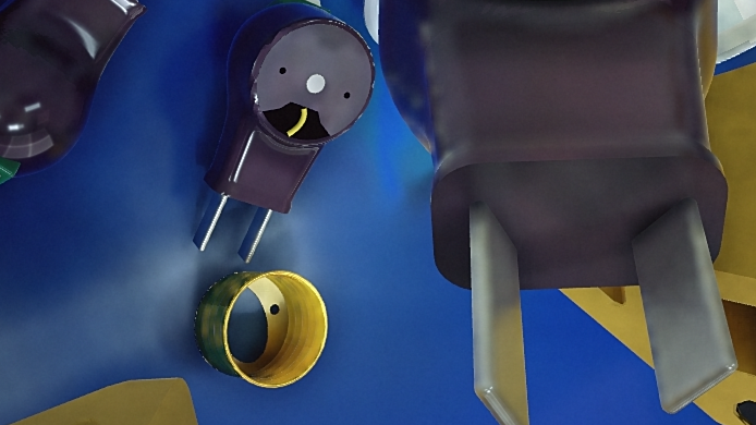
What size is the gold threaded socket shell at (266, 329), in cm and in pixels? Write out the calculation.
Real size ≈ 3.4 cm
Opposite edges: (194, 329), (327, 329)
Size in pixels = 327 - 194 = 133 px
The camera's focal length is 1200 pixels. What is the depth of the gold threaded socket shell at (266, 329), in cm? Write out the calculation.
Distance = focal length × real size / size in pixels = 1200 × 3.4 / 133 = 30.7 cm
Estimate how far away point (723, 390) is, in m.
0.133
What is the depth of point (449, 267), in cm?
9.4
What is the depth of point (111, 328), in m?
0.295
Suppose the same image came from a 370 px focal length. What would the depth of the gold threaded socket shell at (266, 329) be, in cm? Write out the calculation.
Distance = focal length × real size / size in pixels = 370 × 3.4 / 133 = 9.5 cm
